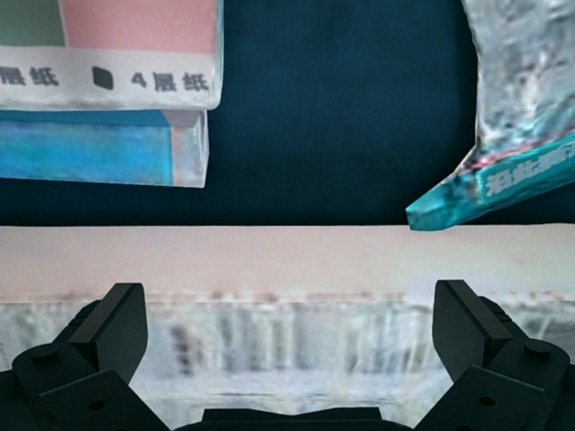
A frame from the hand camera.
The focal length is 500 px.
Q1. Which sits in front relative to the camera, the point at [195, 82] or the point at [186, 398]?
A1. The point at [195, 82] is closest.

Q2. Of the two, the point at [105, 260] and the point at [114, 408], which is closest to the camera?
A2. The point at [114, 408] is closest.

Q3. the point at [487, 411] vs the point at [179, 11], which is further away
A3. The point at [179, 11] is the more distant one.

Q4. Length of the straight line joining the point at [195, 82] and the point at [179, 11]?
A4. Roughly 0.9 in in a straight line.

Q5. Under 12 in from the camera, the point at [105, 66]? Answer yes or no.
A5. Yes

